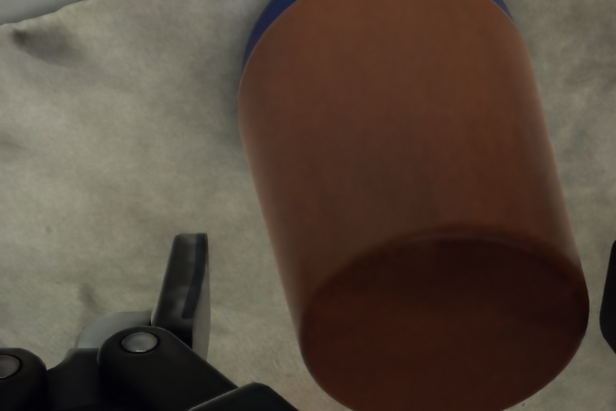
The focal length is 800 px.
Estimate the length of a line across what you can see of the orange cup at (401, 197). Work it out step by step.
Actual span ≈ 6.0 cm
Edges: (267, 231), (556, 160)
Span in pixels = √((556 − 267)² + (231 − 160)²) = 298 px
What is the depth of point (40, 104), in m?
0.232
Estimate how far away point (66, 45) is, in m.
0.217
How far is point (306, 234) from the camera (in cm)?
15.0
